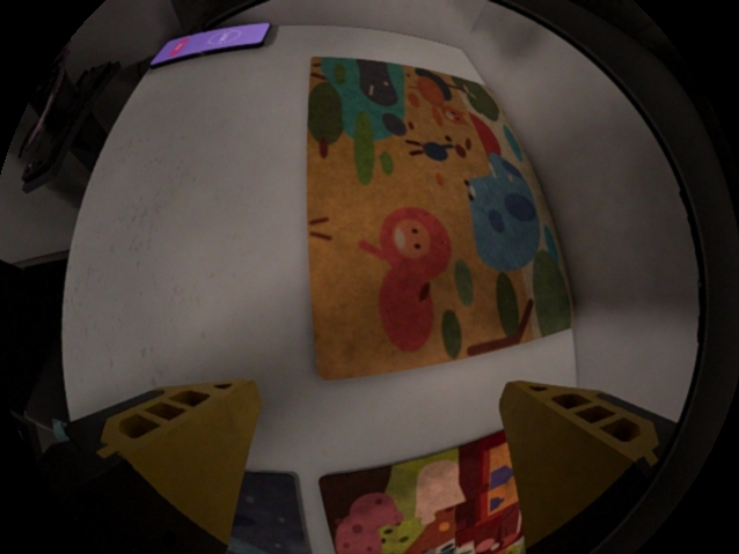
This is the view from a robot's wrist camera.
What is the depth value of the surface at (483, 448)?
5.9 in
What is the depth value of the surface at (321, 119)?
7.4 in
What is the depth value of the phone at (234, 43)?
7.7 in
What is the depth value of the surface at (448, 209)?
7.5 in
